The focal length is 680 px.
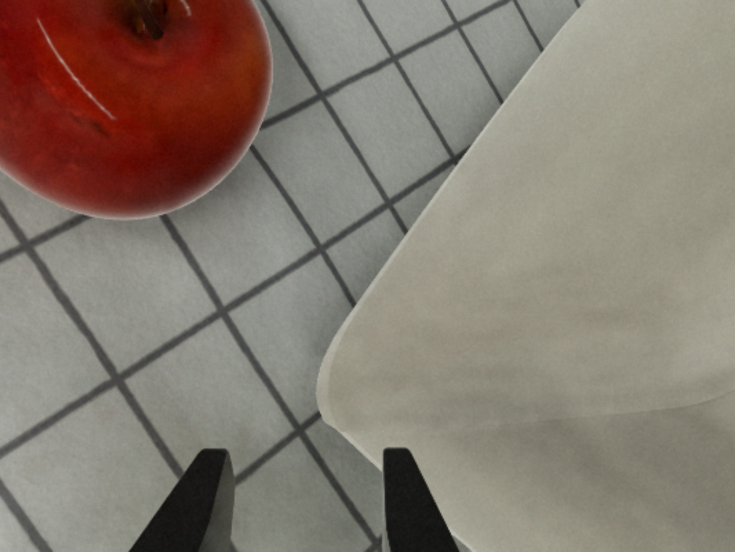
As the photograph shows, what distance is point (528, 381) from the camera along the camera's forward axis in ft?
0.41

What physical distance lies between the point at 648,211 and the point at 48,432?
165mm

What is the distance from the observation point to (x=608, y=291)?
0.377ft

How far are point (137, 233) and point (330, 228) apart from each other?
0.07 metres

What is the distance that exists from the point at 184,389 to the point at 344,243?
0.07m

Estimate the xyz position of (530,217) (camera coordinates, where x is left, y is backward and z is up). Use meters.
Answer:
(-0.037, -0.154, 0.013)

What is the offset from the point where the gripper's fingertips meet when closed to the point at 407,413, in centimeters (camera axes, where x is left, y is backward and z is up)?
(-1.9, -4.9, -0.2)

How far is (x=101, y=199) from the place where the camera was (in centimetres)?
16.1

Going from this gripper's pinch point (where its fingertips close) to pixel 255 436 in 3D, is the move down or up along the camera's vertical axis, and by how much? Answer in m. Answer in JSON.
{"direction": "down", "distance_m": 0.022}

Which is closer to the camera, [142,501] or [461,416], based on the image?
[461,416]

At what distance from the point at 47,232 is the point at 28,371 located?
4.1cm

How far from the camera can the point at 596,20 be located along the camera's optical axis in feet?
0.77

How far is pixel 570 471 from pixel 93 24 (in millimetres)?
134

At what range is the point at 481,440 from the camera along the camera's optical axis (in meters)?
0.14

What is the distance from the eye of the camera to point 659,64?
164mm

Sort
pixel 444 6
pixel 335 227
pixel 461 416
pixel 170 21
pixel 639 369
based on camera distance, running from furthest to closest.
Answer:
pixel 444 6 > pixel 335 227 > pixel 170 21 > pixel 461 416 > pixel 639 369

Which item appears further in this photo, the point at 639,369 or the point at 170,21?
the point at 170,21

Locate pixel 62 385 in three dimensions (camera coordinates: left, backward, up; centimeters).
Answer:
(8.7, -19.3, -3.1)

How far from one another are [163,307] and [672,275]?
0.15 metres

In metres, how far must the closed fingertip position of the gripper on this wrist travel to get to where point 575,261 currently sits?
0.06

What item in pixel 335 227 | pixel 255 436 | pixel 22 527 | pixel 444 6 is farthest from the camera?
pixel 444 6

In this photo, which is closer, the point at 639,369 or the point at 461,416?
the point at 639,369

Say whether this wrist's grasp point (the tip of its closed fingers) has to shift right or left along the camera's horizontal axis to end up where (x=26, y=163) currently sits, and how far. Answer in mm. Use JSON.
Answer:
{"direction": "left", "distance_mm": 68}

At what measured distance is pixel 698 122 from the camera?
5.16 inches

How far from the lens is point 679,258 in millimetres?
107

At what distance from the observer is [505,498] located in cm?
15.8

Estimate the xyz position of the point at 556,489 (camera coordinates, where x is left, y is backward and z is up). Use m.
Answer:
(-0.039, -0.141, -0.044)
